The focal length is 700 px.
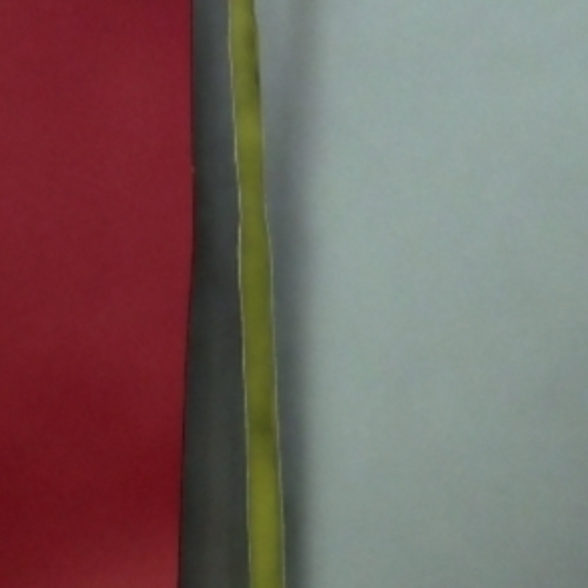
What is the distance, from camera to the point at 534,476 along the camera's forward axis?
0.119 meters

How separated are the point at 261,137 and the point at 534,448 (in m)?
0.073

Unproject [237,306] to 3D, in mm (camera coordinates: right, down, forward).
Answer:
(-10, 2, 128)

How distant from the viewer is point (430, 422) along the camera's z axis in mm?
121

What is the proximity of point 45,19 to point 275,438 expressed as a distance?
97mm

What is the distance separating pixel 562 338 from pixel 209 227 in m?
0.068

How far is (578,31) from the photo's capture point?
0.149 meters

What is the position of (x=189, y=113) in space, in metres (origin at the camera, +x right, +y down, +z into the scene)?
(-0.019, -0.033, 0.127)

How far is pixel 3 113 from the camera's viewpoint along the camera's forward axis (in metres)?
0.134

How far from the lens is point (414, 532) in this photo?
0.378 ft

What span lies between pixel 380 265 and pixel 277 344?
24mm

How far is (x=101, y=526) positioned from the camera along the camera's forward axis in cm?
10.4

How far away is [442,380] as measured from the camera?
0.124m

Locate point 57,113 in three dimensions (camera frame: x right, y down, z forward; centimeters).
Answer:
(-4.5, -3.5, 13.4)

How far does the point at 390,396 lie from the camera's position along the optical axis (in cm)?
12.3

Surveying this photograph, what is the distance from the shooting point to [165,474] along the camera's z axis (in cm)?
10.3
